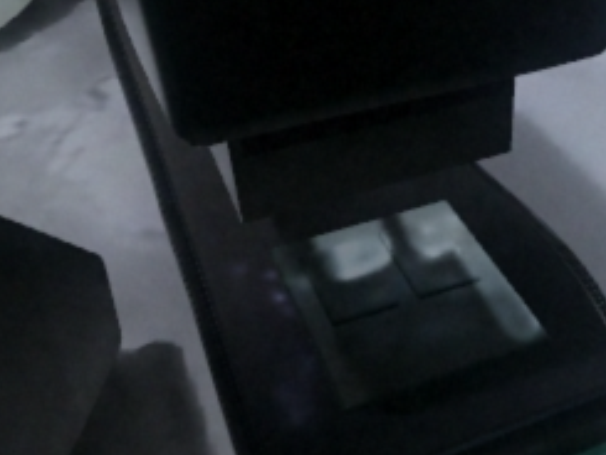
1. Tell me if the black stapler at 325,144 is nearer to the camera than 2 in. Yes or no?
No
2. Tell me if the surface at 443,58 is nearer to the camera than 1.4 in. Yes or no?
No
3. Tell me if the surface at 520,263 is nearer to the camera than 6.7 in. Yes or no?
Yes
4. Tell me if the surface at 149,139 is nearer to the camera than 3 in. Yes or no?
No
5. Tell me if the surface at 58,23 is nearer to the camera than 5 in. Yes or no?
No
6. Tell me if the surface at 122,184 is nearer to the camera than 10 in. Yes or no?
Yes
